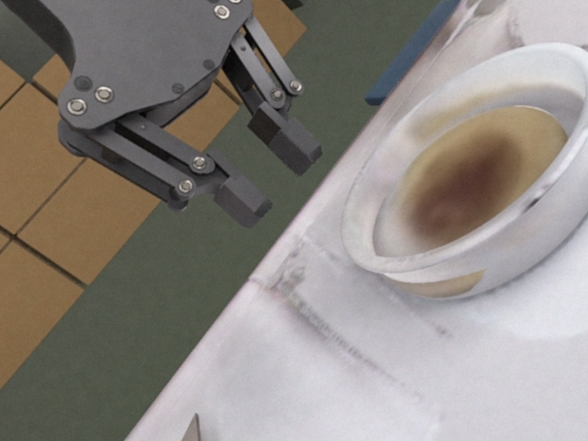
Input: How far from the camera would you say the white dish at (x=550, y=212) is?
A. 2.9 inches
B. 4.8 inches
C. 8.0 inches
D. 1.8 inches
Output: C. 8.0 inches
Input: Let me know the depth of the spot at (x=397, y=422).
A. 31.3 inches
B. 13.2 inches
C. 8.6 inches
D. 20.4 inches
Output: C. 8.6 inches
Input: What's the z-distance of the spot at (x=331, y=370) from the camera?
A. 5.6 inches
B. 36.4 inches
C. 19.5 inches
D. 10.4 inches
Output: D. 10.4 inches
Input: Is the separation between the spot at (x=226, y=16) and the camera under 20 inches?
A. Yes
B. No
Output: A. Yes
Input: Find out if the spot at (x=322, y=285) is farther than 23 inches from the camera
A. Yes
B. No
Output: B. No
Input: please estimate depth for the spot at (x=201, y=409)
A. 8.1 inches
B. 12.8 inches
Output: B. 12.8 inches
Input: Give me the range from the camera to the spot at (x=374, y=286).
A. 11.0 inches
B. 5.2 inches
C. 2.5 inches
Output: A. 11.0 inches
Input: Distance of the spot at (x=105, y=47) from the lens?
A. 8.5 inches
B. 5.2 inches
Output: A. 8.5 inches
